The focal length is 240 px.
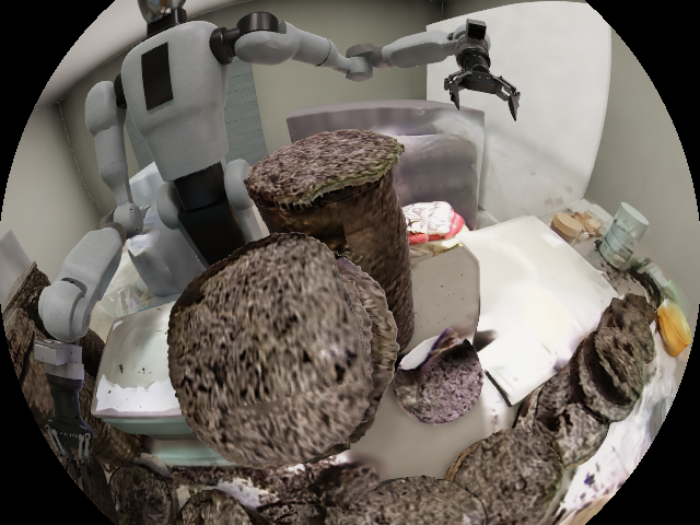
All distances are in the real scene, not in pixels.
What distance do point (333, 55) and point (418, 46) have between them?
0.719 feet

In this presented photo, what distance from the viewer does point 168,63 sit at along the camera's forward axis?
0.893 ft

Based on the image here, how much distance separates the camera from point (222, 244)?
0.639 metres

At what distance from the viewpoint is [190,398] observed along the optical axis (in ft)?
0.487

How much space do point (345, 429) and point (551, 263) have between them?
0.862 metres

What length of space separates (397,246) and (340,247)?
83mm

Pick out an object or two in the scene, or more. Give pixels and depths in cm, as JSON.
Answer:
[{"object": "rough brown disc", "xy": [339, 166], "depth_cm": 23.9}, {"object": "speckled round disc", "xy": [288, 305], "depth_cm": 19.5}]

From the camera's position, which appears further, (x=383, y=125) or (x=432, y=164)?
(x=432, y=164)

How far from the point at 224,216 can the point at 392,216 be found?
0.472 m

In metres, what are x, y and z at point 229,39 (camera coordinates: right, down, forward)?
(-0.259, -0.476, 0.316)

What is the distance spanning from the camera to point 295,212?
24.0 centimetres

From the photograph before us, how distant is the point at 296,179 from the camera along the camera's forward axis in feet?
0.771

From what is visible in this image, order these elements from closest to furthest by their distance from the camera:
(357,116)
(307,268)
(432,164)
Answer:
1. (307,268)
2. (357,116)
3. (432,164)

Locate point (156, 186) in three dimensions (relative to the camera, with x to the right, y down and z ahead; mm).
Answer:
(-1259, -496, 1177)

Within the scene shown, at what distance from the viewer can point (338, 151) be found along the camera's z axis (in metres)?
0.279

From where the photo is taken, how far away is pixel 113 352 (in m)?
0.286

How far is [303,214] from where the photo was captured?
9.49 inches

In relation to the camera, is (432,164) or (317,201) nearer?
(317,201)
